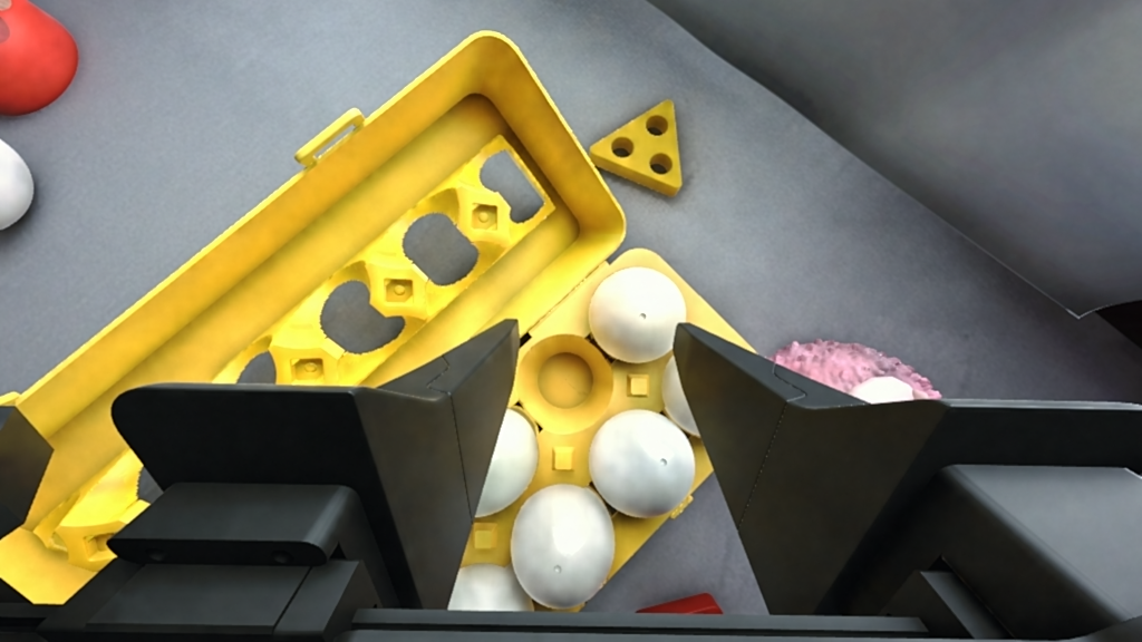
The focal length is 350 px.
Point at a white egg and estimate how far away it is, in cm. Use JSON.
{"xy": [649, 484], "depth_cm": 11.6}
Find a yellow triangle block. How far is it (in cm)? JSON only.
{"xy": [665, 151], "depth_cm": 18.2}
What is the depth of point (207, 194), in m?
0.19
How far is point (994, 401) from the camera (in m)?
0.04
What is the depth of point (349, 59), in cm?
19.9
